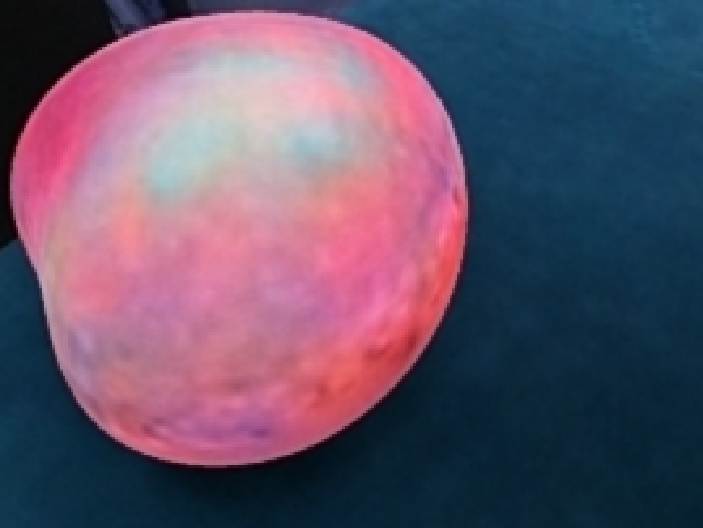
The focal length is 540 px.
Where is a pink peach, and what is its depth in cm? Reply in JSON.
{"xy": [179, 241], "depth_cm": 6.1}
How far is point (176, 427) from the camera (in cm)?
6.7
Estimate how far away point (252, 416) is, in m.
0.07
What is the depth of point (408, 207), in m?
0.07
